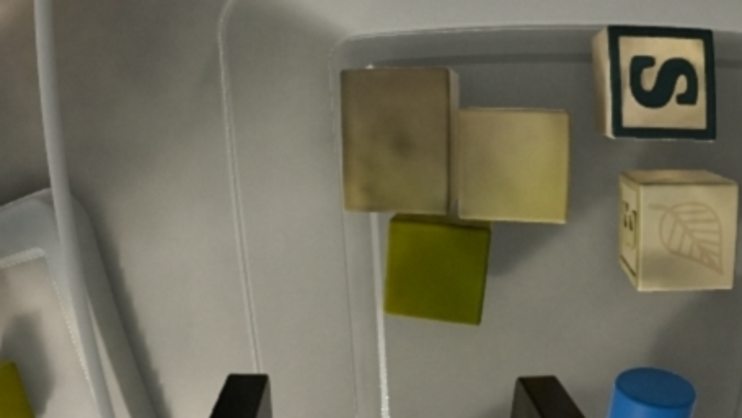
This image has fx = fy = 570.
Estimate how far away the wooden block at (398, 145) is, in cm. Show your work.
True span ≈ 4.0 cm
Edge pixels: (398, 67), (398, 213)
Apparent span = 213 - 67 = 146 px
Distance from the camera = focal length · true span / apparent span = 570 · 4.0 / 146 = 15.6 cm
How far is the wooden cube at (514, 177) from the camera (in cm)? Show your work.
True span ≈ 3.0 cm
Edge pixels: (514, 108), (514, 220)
Apparent span = 220 - 108 = 112 px
Distance from the camera = focal length · true span / apparent span = 570 · 3.0 / 112 = 15.3 cm
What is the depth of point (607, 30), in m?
0.126
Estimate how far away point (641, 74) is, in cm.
12.7
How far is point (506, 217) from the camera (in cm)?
14.8
